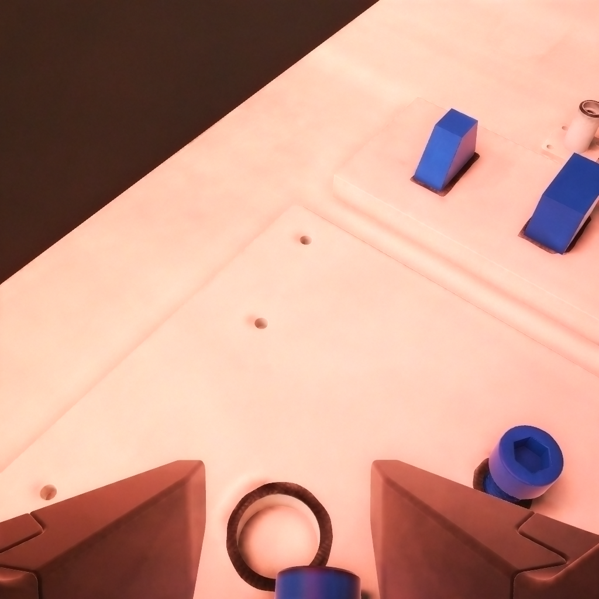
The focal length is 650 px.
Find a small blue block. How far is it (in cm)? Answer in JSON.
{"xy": [443, 151], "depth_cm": 18.6}
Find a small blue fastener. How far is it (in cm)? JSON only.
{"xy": [525, 477], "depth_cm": 12.3}
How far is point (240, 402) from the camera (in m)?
0.150
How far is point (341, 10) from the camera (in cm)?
27.7
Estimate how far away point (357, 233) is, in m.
0.194
